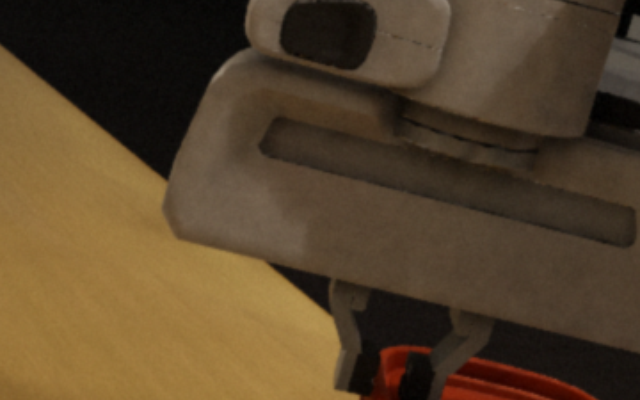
Tell me if the point at (x=562, y=253) is farther away than the point at (x=272, y=336). Format: JSON
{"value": false}
If I'm looking through this camera, how far away is the point at (x=134, y=246), in millimeters? Format: JSON
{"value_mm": 952}
Looking at this photo, what's the depth of the point at (x=498, y=221), in millimeters? Format: JSON
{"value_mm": 433}
Does the point at (x=480, y=201) sit beyond the 300 mm mark from the camera? Format: JSON
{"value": true}
How far apart, point to point, are the point at (x=480, y=201) and the point at (x=260, y=176), in millimeters? Format: JSON
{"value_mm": 81}
From this vantage point, how far off is the point at (x=623, y=290), in millimeters? Format: JSON
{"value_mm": 439}
What depth would a depth sensor at the camera report for the point at (x=260, y=176), in millimeters? Format: JSON
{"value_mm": 429}
